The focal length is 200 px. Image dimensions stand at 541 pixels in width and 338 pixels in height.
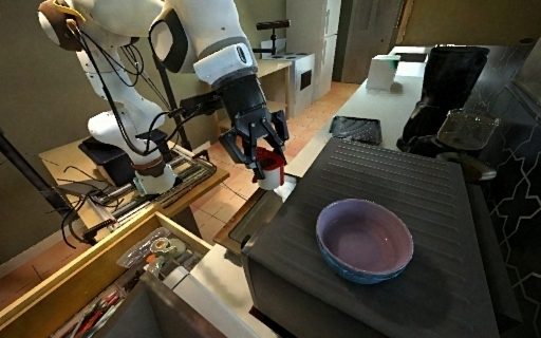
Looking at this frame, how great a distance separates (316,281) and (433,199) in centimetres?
28.0

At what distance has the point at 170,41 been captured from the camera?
1.071 ft

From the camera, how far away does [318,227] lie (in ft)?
0.913

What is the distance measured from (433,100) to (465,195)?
60.1cm

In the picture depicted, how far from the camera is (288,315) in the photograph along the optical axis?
1.167 ft

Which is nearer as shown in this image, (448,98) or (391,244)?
(391,244)

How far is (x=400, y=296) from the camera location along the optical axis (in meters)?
0.252

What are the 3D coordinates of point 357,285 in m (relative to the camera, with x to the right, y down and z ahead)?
(0.114, 0.152, 0.265)

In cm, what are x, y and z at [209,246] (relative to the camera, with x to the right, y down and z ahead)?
(-20.3, 26.0, 68.0)

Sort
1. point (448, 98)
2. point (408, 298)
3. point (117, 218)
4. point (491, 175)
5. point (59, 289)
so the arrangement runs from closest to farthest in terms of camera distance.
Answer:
point (408, 298) < point (491, 175) < point (59, 289) < point (448, 98) < point (117, 218)

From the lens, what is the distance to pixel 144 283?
16.1 cm

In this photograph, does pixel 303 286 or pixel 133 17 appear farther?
pixel 133 17

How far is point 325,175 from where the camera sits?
0.447 m

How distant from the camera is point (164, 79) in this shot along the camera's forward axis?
44.68 inches

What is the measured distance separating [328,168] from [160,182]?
0.790 metres

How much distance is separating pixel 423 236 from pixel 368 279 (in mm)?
156

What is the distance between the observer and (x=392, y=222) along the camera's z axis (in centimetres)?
28.5
